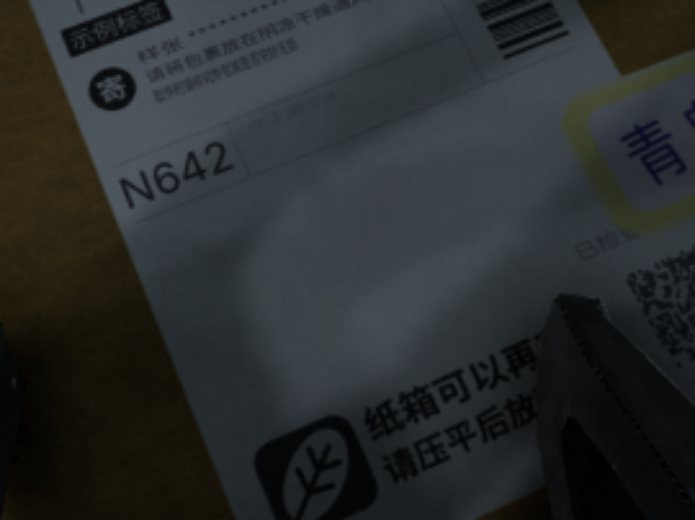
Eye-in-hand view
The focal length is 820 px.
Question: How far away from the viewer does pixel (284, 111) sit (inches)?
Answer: 4.6 in

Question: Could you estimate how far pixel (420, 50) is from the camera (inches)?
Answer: 4.7 in

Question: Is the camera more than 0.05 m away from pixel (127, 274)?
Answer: yes

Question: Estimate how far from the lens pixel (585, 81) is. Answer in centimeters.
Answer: 12.1 cm

